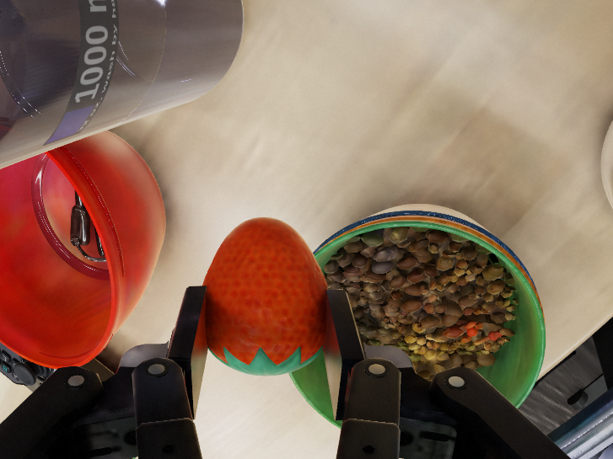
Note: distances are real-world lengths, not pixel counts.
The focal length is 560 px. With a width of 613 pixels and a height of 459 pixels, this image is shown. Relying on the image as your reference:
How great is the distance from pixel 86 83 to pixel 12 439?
0.105 metres

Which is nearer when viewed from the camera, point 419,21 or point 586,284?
point 419,21

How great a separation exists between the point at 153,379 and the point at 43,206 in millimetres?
267

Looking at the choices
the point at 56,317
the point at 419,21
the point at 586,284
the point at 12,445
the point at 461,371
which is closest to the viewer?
the point at 12,445

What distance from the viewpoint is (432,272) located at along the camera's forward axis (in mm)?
252

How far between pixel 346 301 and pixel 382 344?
134mm

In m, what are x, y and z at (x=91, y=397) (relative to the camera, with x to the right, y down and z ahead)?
(-0.047, 0.038, 0.115)

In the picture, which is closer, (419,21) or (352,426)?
(352,426)

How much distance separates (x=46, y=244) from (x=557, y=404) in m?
1.415

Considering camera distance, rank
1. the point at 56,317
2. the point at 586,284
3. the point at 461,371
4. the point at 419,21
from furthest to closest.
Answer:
the point at 56,317 → the point at 586,284 → the point at 419,21 → the point at 461,371

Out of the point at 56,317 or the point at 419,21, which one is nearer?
the point at 419,21

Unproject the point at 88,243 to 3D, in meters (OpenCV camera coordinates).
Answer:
(-0.138, 0.010, 0.337)

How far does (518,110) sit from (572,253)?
79 mm

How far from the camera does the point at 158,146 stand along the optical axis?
308 mm

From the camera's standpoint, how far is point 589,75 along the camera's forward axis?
23.5 centimetres

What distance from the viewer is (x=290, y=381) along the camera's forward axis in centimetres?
34.0

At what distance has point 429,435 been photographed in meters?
0.124

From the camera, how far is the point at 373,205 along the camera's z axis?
287 millimetres

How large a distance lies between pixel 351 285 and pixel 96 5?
0.176m

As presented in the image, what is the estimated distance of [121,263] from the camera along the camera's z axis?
0.249 m

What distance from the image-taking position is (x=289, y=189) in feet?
0.970

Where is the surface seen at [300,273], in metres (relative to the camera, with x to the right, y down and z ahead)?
(-0.002, 0.013, 0.162)

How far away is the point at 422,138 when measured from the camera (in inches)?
10.55
